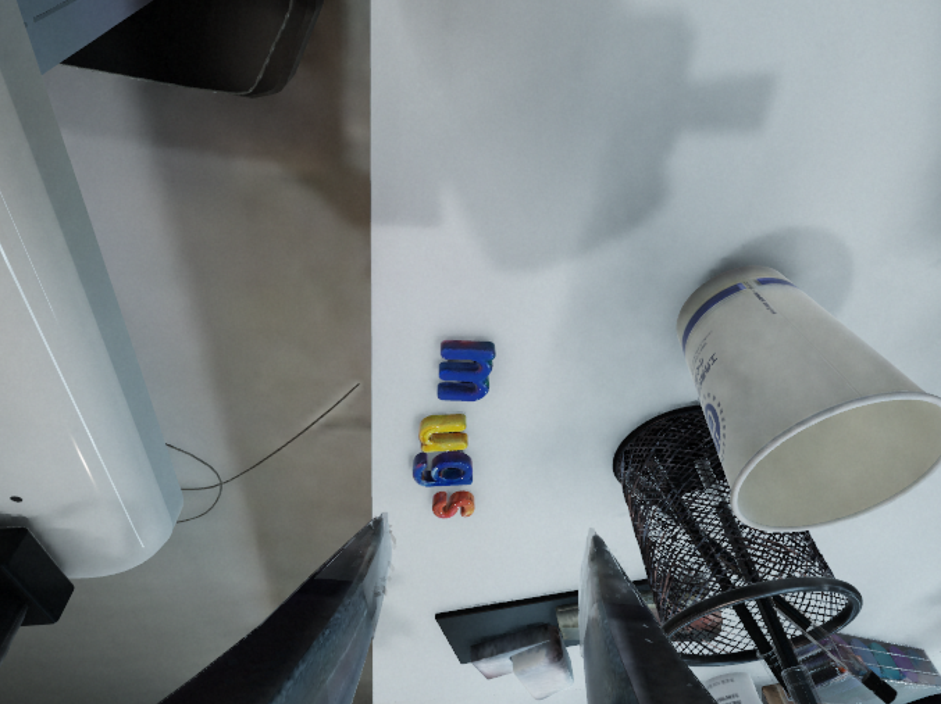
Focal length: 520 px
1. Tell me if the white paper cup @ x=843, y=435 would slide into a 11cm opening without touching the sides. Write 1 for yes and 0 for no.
1
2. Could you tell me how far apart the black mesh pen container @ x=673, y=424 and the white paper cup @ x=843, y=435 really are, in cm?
8.0cm
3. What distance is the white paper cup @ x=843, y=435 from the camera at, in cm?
20.5cm
